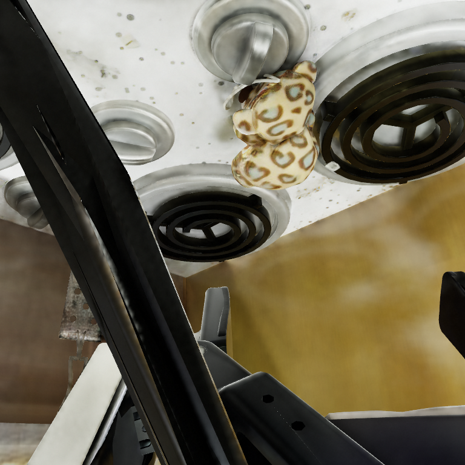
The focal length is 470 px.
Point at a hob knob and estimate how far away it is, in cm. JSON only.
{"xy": [265, 46], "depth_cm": 19.9}
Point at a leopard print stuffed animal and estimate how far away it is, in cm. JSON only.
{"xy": [291, 143], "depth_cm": 23.1}
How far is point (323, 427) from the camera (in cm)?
8.0
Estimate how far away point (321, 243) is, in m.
0.37
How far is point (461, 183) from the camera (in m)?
0.31
